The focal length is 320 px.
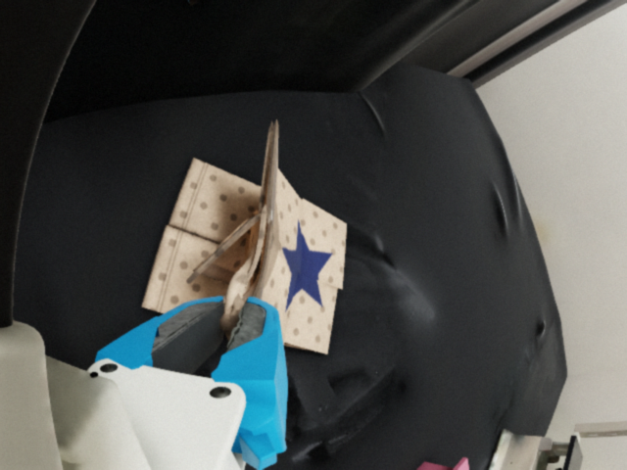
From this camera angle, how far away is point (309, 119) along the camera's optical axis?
0.47 m

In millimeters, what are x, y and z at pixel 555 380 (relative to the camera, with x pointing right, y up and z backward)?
(860, -516, -829)

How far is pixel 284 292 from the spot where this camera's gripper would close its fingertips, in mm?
121

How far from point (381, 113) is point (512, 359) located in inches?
25.86

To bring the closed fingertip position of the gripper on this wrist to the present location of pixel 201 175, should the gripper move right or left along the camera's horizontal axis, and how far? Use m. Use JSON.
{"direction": "left", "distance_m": 0.078}

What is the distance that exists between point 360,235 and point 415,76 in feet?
1.75

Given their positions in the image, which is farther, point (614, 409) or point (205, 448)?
point (614, 409)

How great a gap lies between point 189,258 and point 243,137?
0.576 feet

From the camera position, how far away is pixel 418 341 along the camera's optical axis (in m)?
0.47

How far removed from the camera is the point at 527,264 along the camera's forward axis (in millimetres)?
835

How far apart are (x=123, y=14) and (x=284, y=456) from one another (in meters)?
0.47

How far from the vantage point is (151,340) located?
11.7 cm

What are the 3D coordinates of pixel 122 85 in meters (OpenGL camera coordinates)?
(-0.205, 0.161, -0.278)

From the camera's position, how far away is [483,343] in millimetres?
580

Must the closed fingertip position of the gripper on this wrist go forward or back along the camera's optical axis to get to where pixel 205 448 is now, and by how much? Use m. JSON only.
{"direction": "back", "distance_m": 0.124}

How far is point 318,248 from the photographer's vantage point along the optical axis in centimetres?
38.1

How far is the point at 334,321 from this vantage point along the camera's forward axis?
0.39 m

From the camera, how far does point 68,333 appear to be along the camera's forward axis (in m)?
0.23

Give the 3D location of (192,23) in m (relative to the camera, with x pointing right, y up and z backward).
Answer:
(-0.115, 0.201, -0.246)

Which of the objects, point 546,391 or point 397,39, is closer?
point 397,39

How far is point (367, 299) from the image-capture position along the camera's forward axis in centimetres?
43.5

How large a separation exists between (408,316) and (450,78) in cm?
80.9

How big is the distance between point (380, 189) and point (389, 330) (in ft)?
0.73

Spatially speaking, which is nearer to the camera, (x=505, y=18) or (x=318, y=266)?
(x=318, y=266)

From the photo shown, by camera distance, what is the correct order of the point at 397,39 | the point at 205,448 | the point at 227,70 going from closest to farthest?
the point at 205,448
the point at 227,70
the point at 397,39

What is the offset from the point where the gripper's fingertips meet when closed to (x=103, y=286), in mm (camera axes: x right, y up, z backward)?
(-154, -2, -66)

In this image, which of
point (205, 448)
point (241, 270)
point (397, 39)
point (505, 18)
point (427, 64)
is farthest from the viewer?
point (427, 64)
